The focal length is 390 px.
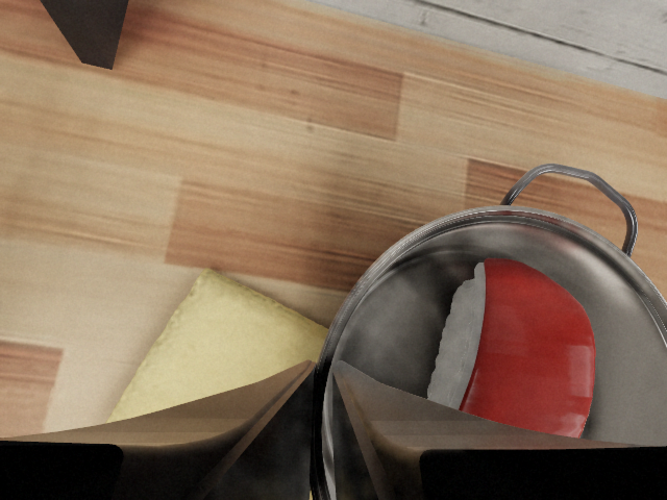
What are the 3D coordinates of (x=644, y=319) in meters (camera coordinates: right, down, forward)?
(0.082, 0.018, 0.102)

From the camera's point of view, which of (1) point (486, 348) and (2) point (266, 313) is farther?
(2) point (266, 313)

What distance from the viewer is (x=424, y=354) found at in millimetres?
114

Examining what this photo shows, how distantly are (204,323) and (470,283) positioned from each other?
8.2 centimetres

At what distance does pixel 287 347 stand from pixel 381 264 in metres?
0.057

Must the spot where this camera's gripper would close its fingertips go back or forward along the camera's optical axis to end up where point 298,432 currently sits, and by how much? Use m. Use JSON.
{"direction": "back", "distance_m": 0.039}

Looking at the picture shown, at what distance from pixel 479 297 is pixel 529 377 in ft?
0.067

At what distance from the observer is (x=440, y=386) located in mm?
103

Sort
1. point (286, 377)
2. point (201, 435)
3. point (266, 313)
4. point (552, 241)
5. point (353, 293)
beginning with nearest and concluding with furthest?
point (201, 435)
point (286, 377)
point (353, 293)
point (552, 241)
point (266, 313)

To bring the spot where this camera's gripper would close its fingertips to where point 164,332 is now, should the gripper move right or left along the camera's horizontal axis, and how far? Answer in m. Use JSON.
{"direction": "left", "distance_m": 0.051}

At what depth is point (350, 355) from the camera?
11.0 centimetres

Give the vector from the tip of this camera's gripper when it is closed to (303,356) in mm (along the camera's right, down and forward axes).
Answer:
(-7, 4, 32)

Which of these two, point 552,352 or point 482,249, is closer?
point 552,352

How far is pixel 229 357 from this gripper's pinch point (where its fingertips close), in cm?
4.2

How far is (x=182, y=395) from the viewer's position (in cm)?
12.0

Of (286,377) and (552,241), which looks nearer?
(286,377)

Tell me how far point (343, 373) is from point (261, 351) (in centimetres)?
6.5

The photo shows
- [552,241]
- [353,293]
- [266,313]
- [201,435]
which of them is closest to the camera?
[201,435]

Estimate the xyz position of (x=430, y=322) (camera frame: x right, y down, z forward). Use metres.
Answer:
(0.029, 0.022, 0.116)

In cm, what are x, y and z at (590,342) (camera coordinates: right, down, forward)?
(6.2, 2.2, 9.4)

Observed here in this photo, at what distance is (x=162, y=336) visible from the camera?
0.121 metres

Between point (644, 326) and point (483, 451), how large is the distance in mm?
95

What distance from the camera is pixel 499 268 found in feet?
0.331

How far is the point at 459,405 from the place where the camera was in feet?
0.290

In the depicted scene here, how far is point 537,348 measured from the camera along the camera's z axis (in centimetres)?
8.8

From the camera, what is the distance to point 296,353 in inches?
5.02

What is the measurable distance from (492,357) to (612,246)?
0.143 ft
